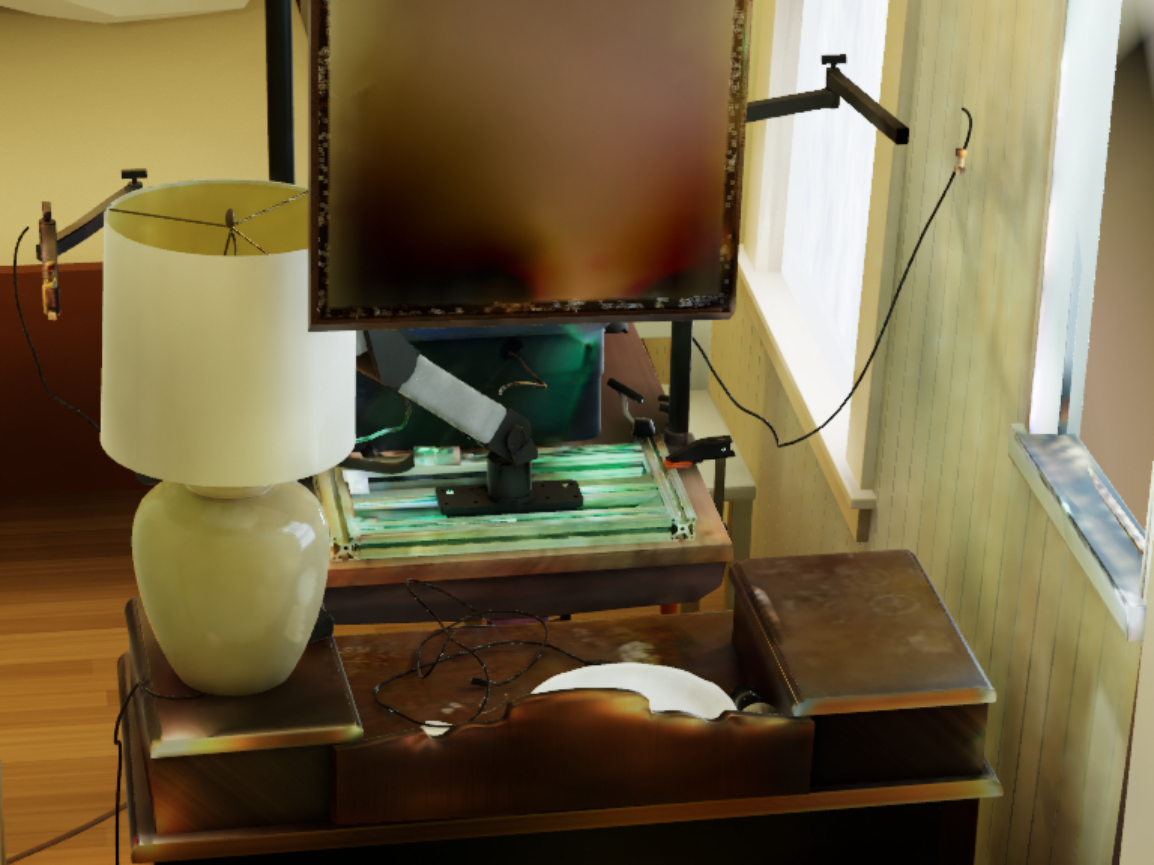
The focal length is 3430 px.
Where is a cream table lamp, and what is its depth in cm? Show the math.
Position in the image: (229, 583)
Edges: (138, 587), (324, 587)
Size in pixels = 324 - 138 = 186 px
True size ≈ 21.4 cm
Depth = focal length * true size / size in pixels = 3430 * 21.4 / 186 = 394.6 cm
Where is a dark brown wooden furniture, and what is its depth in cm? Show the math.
Position in the image: (211, 754)
Edges: (146, 776), (360, 719)
Size in pixels = sqrt((360 - 146)^2 + (776 - 719)^2) = 221 px
True size ≈ 25.5 cm
Depth = focal length * true size / size in pixels = 3430 * 25.5 / 221 = 395.8 cm
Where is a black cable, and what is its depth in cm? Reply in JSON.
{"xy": [484, 684], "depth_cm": 427.7}
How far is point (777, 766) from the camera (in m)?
4.04
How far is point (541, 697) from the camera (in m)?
3.95
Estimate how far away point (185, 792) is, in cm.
393.6
